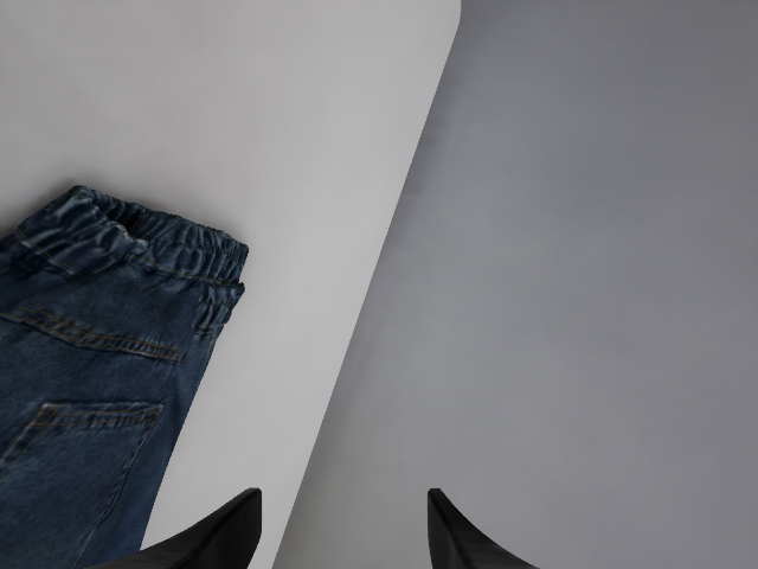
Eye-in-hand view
Operator: The spot at pixel (122,61) is the target. How far do I shift sideways and vertically to align, in centimeters? Reply in plain English.
Robot: Jog 12.3 cm left and 21.8 cm up.
Operator: How far ahead along the tool axis is the spot at pixel (364,158) from the TCP, in centimeters? Reply in plain English.
Robot: Still 26.6 cm.
Operator: What offset, measured in the gripper's frame, separates the fingertips from the spot at pixel (169,19), in centimeters? Reply in plain English.
Robot: Move the gripper 10.5 cm left, 24.9 cm up and 4.4 cm forward.
Operator: Tell me how much farther the gripper must advance to line up with the spot at pixel (122,61). Answer in centimeters. Reply in plain English.
Robot: 3.3 cm in the pointing direction.
